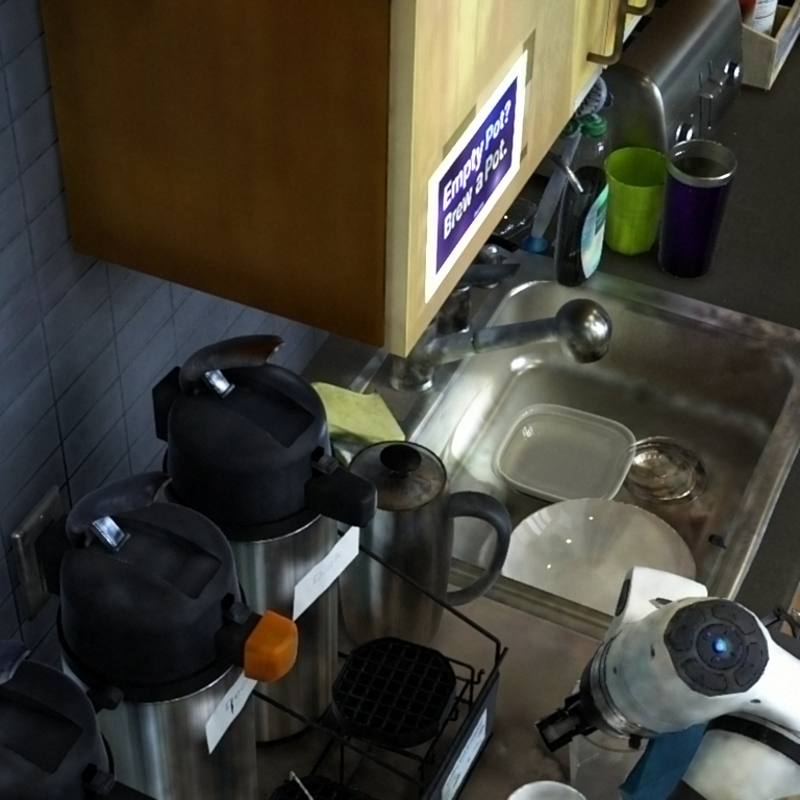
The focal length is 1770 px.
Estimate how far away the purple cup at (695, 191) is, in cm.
215.9
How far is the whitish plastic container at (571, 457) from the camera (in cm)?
214.0
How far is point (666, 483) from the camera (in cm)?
214.3
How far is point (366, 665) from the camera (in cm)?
162.7
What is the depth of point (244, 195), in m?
1.343
